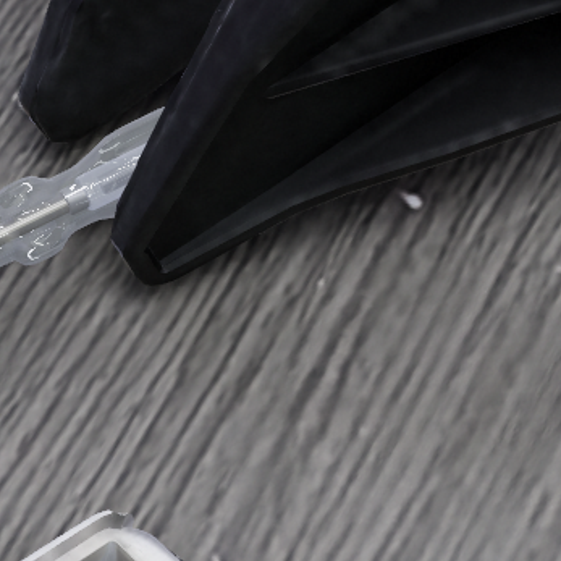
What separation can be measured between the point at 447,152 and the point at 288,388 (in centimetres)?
4.1

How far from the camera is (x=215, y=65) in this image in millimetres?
474

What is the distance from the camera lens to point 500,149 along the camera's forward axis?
1.688ft

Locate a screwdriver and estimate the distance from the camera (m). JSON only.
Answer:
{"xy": [34, 217], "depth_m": 0.499}

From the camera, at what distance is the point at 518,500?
47.4 cm

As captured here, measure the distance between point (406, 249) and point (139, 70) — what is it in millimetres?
50

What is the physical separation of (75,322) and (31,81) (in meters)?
0.038

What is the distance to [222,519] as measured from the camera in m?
0.477

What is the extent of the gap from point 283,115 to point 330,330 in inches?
1.27

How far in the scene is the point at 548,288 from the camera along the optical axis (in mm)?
497

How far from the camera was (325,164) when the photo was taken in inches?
19.65

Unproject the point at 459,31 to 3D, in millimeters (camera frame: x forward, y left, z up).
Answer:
(478, -25, 35)

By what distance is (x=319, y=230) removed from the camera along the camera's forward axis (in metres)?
0.508

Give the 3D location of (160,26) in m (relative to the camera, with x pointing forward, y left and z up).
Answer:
(0.513, 0.018, 0.038)

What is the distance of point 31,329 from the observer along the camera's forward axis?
0.501 metres

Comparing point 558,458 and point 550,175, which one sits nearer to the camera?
point 558,458
